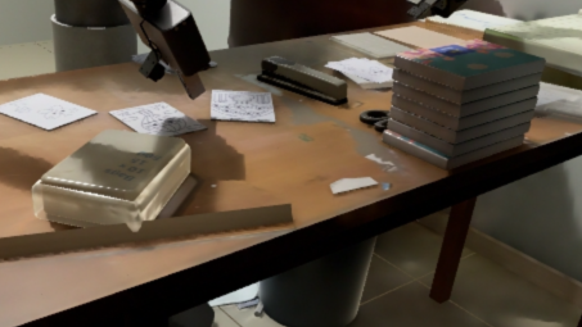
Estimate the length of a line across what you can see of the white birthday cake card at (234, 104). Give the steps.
Actual size ≈ 9.5 cm
Endpoints: (210, 103), (273, 106)
Size in the image = √((273 - 210)² + (106 - 103)²) = 63 px
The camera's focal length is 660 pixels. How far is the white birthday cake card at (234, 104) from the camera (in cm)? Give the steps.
Distance from the camera = focal length · actual size / size in the image = 660 · 9.5 / 63 = 99.5 cm
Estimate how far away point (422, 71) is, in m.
0.831
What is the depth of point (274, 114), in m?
0.980
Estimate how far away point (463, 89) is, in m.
0.793
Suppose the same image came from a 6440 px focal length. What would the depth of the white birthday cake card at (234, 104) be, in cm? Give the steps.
Distance from the camera = focal length · actual size / size in the image = 6440 · 9.5 / 63 = 971.1 cm
